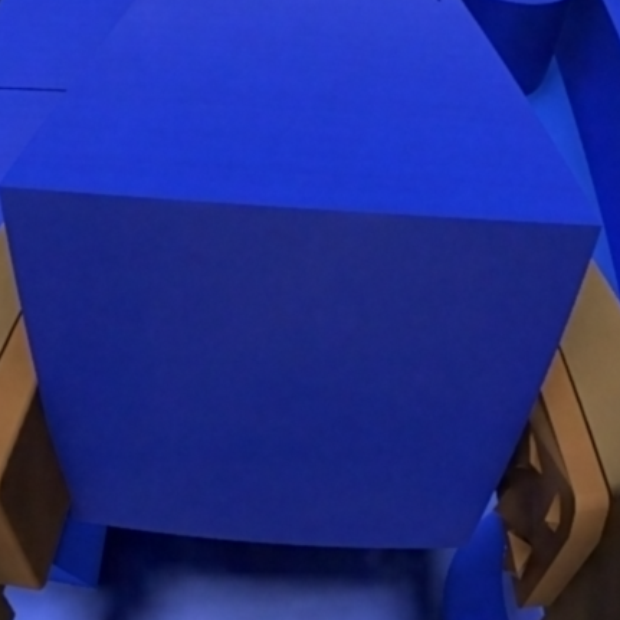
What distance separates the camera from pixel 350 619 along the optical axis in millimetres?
91

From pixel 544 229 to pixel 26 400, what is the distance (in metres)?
0.030

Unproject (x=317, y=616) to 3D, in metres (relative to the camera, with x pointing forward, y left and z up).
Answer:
(0.091, -0.002, -0.041)

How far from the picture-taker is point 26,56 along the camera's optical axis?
0.312 ft

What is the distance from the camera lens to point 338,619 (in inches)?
3.57

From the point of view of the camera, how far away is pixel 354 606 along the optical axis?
92mm

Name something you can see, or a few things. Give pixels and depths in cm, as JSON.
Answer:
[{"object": "blue table leg", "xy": [242, 281], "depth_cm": 3.5}]

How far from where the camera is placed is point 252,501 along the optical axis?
0.048 m

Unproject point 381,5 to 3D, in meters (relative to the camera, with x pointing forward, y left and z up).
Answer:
(0.058, -0.007, 0.026)

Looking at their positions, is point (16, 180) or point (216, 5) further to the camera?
point (216, 5)

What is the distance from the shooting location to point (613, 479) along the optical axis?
0.118 feet

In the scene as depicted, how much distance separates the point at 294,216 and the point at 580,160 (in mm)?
116

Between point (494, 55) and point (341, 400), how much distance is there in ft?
0.093

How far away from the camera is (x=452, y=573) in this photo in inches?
3.60

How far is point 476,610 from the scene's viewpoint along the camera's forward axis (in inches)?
3.06
